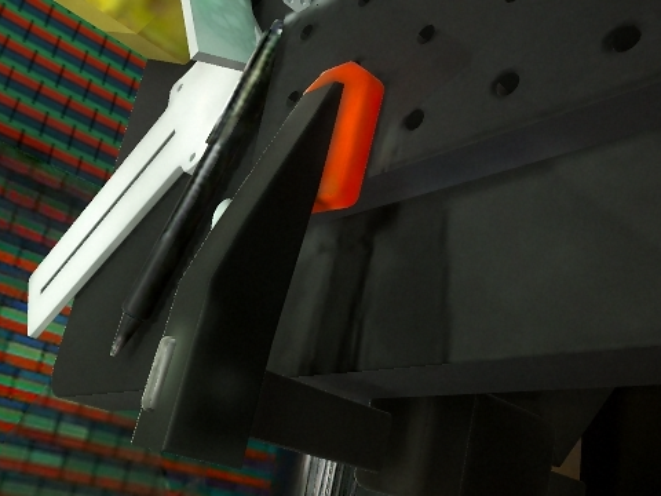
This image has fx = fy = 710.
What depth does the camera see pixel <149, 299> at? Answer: Measured from the camera, pixel <149, 299> is 24.5 centimetres away.
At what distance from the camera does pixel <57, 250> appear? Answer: The camera is separated from pixel <57, 250> by 33.2 centimetres.
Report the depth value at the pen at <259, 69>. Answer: The pen at <259, 69> lies at roughly 24.4 centimetres from the camera.
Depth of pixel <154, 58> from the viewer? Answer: The distance from the camera to pixel <154, 58> is 34.5 centimetres.
